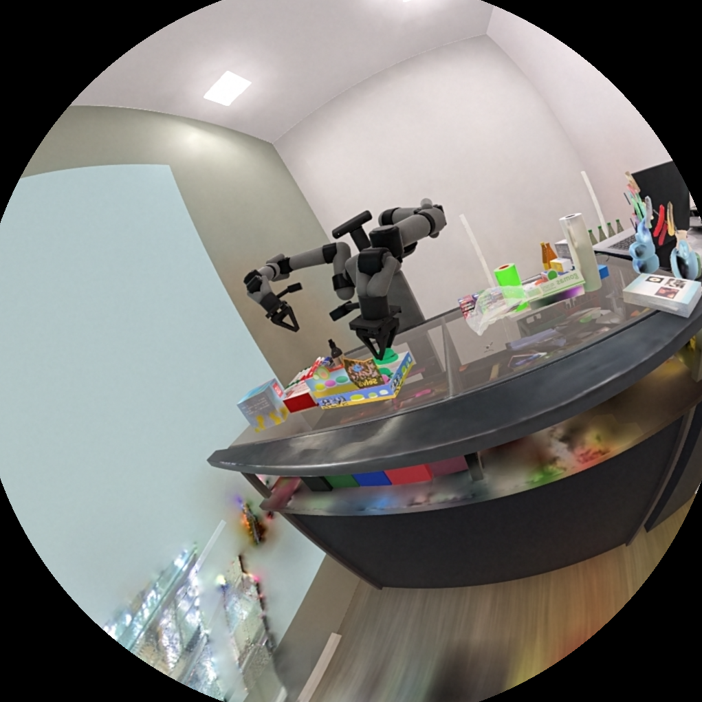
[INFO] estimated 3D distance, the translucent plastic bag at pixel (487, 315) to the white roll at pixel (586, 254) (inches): 11
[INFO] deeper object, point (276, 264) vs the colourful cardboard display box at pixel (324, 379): point (276, 264)
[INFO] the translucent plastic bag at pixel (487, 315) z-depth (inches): 17
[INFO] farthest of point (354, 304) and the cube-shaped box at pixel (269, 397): cube-shaped box at pixel (269, 397)
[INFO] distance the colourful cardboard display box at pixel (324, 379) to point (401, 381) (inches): 6
